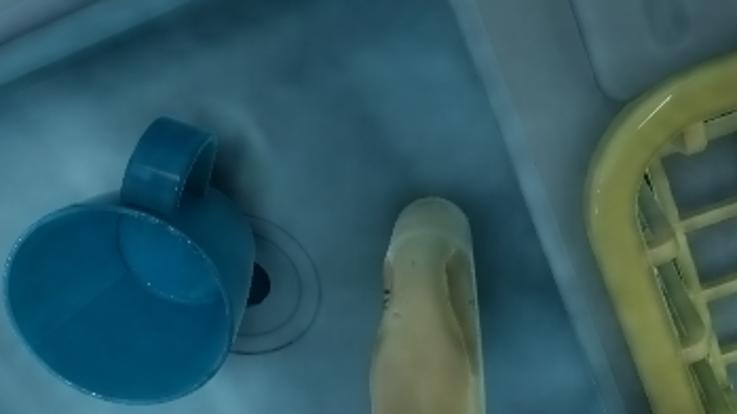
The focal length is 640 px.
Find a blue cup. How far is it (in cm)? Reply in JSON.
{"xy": [155, 258], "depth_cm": 20.2}
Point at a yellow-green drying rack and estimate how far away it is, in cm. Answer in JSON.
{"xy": [649, 134], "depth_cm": 11.6}
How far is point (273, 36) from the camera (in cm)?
17.9
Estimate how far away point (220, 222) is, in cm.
17.5
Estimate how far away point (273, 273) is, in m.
0.208
